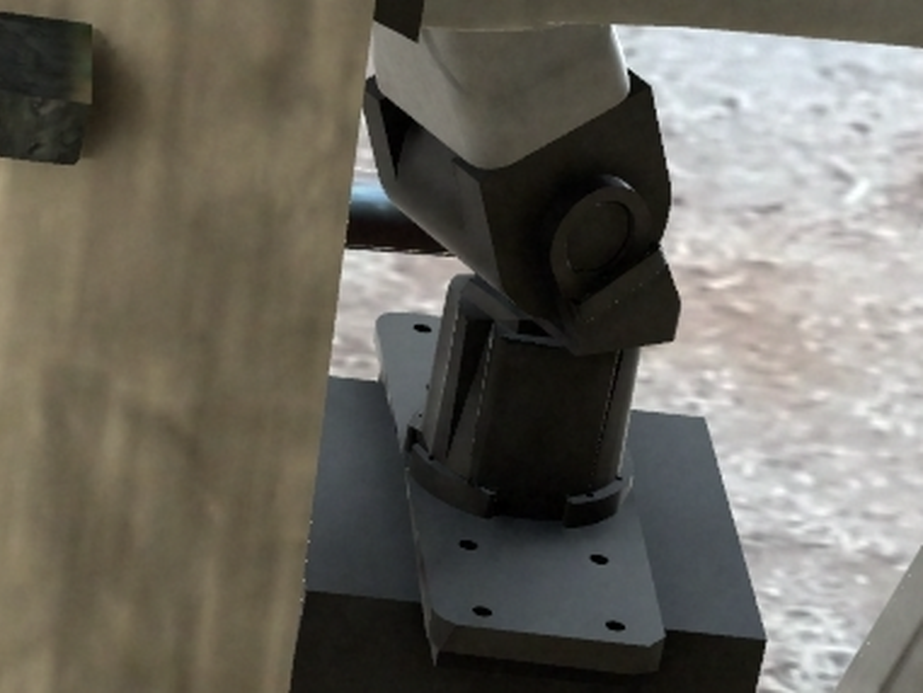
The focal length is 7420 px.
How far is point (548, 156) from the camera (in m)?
2.170
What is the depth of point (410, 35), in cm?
161.3
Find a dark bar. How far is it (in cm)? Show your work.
Pixel: (30, 83)
Endpoints: (24, 159), (35, 17)
Apparent size = √((35 - 24)² + (159 - 17)²) = 142 px
True size ≈ 2.9 cm
Distance = focal length × true size / apparent size = 7420 × 2.9 / 142 = 151.5 cm
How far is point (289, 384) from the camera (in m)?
1.498
